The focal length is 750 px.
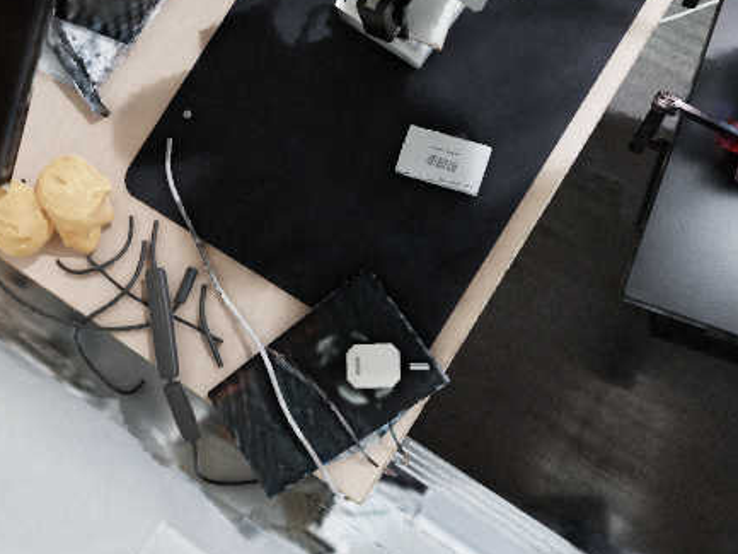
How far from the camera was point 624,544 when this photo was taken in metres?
1.421

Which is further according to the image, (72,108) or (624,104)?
(624,104)

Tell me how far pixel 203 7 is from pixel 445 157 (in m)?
0.345

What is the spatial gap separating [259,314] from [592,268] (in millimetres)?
893

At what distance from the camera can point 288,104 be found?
2.758 ft

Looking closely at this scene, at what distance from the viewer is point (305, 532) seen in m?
0.916

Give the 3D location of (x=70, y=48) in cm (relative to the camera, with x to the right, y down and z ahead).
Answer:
(-35.3, -27.0, 88.5)

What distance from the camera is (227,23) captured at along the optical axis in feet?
2.844

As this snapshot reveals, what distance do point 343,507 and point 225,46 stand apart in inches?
22.24

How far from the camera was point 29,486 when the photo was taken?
67.5cm

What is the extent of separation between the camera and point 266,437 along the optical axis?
772 mm

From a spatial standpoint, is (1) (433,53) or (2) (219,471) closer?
(1) (433,53)

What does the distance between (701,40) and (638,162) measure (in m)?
0.285

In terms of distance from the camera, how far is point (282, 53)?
2.792 ft

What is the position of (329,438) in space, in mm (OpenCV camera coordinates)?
(-40, 165, 761)

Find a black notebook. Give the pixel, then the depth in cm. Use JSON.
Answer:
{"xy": [357, 314], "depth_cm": 77.2}

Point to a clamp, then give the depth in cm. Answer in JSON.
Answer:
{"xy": [730, 138], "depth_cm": 77.2}

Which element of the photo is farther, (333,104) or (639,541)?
(639,541)

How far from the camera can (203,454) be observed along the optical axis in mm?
950
